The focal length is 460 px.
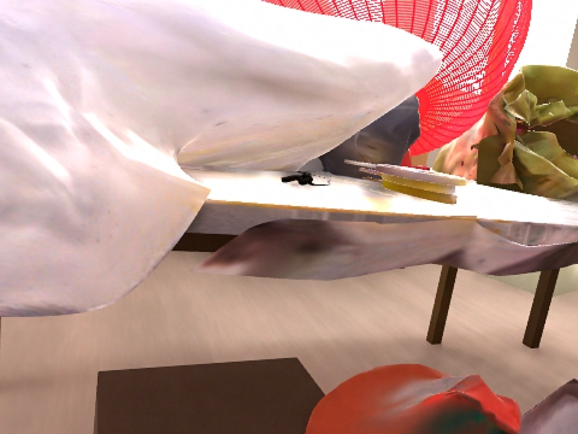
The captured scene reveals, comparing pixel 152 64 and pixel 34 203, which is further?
pixel 152 64

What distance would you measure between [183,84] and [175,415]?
543mm

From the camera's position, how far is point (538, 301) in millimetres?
1982

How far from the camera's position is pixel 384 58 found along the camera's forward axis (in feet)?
1.86

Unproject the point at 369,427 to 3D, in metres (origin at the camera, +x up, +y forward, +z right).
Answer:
(-0.285, 0.616, 0.109)

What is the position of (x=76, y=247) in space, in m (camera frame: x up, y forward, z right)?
(-0.019, 0.287, -0.132)

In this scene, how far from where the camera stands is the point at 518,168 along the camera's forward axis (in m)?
1.01

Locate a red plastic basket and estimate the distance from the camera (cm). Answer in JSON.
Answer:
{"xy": [523, 23], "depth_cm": 104.4}

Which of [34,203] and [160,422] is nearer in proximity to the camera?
[34,203]

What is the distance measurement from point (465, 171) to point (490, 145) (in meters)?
0.19

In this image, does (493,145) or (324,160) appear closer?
(324,160)

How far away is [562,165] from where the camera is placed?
101.5cm

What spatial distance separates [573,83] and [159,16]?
1.17 metres

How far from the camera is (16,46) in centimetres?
39.2

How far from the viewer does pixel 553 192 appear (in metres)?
0.99

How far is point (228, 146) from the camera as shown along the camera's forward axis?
553 millimetres

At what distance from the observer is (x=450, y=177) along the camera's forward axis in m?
0.57

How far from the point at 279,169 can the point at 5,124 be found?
0.40 meters
